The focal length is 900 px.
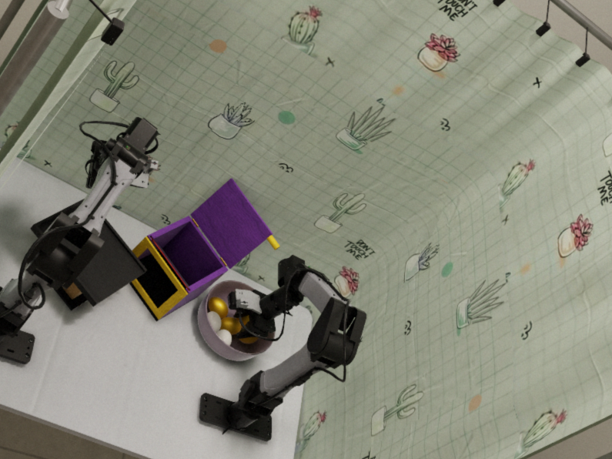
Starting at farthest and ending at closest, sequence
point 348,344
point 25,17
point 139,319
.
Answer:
point 25,17 > point 139,319 > point 348,344

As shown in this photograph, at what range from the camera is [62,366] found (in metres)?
1.962

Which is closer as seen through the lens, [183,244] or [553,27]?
[183,244]

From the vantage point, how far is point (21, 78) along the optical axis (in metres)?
0.919

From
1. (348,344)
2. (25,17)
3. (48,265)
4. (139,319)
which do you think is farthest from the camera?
(25,17)

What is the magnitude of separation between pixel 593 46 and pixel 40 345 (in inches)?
84.25

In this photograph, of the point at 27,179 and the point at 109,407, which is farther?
the point at 27,179

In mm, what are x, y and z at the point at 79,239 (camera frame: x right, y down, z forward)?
(-404, 19, 1607)

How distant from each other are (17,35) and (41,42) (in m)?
2.336

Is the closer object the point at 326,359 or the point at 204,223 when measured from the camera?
the point at 326,359

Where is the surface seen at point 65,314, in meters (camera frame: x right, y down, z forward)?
(-0.543, 0.192, 2.036)

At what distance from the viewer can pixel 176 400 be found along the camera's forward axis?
2.100 metres

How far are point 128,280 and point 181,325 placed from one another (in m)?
0.226

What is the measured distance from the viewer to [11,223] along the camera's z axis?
2072 mm

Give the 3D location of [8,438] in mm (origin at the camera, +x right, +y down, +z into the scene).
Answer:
(-856, 600, 2594)

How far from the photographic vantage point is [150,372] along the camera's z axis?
82.53 inches

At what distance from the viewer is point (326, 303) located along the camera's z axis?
1.983 m

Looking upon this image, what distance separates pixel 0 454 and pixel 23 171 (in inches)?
34.86

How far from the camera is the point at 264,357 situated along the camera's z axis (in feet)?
7.682

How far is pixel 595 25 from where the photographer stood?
1.860 metres

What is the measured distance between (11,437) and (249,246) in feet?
3.276

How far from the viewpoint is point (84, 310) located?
81.56 inches

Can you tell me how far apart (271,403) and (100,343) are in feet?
1.361
